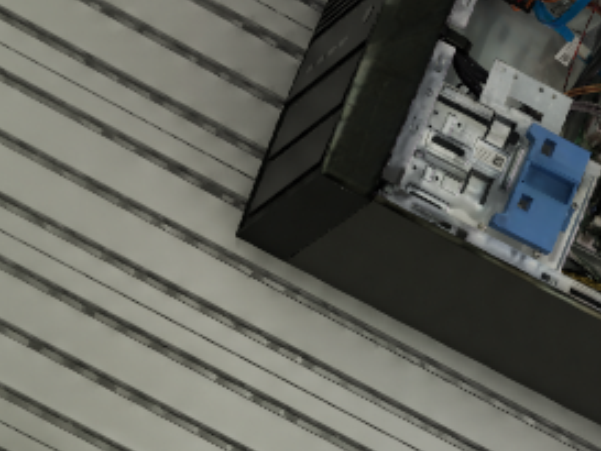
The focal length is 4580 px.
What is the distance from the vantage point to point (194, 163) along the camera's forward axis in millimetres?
3180

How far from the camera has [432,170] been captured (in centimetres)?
305.4

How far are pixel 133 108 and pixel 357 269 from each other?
0.194 m

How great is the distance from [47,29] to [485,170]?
1.082 ft

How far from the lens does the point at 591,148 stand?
3.264 meters

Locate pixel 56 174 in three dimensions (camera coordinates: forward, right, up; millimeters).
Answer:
(3143, -167, 35)

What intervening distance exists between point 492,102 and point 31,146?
32.0 centimetres

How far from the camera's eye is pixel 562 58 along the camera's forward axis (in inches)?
126.84

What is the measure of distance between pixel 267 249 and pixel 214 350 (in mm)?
82

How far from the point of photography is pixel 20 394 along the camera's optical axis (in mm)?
3098

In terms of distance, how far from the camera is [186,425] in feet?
10.316

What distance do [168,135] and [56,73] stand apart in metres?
0.089

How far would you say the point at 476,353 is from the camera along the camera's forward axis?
3197 mm

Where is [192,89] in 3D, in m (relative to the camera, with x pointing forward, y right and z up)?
(3.193, -0.075, 0.095)

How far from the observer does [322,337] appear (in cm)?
318.1

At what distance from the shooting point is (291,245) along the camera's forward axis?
10.335ft

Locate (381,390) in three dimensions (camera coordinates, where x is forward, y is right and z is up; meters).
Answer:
(3.186, 0.057, -0.115)
